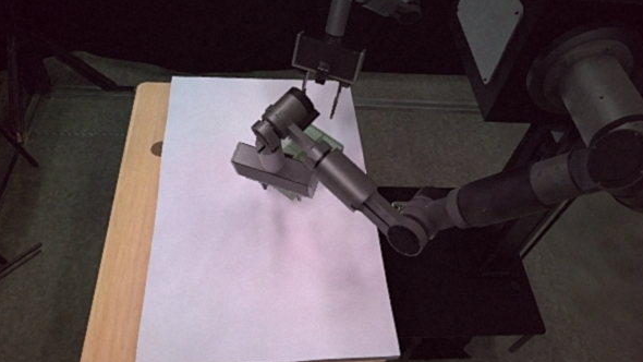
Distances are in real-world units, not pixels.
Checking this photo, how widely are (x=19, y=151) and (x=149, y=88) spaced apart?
0.777 metres

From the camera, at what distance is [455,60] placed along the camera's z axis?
2.346 m

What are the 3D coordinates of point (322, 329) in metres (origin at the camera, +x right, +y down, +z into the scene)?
(0.001, 0.292, 0.973)

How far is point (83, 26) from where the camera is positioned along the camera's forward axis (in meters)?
2.144

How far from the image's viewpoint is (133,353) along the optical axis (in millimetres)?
926

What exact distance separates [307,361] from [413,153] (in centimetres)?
137.8

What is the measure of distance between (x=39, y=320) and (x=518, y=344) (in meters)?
1.454

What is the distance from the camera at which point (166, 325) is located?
94.5cm

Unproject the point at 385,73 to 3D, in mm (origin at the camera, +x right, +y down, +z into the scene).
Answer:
(318, -535, 2478)

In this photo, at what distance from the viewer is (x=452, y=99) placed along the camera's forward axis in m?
2.413

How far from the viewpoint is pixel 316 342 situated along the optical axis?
0.955m

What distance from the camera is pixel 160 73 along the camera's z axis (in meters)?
2.294

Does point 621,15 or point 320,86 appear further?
point 320,86

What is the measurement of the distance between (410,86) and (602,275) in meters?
1.179

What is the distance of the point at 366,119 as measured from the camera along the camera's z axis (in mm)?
2260

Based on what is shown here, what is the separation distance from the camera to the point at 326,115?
134.6 centimetres

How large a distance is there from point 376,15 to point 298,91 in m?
1.468

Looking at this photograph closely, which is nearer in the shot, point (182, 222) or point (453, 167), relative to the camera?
point (182, 222)

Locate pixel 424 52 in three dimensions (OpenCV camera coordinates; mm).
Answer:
(476, -591, 2293)

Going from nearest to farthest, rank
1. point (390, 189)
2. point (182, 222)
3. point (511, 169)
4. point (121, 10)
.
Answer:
point (511, 169), point (182, 222), point (390, 189), point (121, 10)

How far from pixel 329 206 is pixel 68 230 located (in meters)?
1.085

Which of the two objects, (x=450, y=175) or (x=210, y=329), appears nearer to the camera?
(x=210, y=329)

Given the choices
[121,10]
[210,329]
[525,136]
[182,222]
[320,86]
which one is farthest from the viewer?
[121,10]
